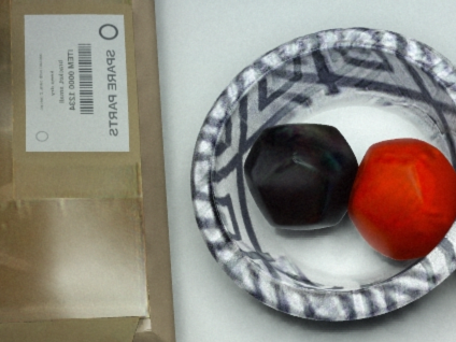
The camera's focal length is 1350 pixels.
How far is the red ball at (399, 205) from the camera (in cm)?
65.2
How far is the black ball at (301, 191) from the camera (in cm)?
65.6
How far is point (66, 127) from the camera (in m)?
0.665
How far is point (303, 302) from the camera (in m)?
0.638
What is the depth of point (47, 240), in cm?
64.4
